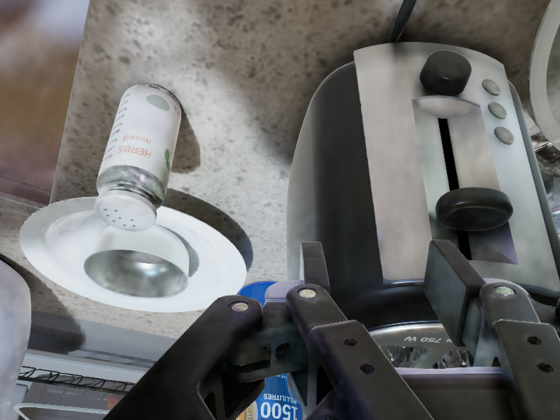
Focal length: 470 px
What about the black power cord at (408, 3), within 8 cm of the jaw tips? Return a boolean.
false
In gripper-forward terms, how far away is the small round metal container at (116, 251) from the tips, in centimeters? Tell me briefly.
33.5 cm or so.
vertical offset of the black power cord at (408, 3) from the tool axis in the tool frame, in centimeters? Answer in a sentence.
It's 9.3 cm up.
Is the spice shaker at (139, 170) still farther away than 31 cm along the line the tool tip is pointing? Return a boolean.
false
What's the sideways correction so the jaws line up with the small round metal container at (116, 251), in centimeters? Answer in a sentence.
That's 22.2 cm left.
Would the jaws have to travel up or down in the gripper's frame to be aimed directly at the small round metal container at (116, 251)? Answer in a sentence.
The gripper should go down.
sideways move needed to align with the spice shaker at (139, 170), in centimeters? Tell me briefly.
Approximately 12.5 cm left.
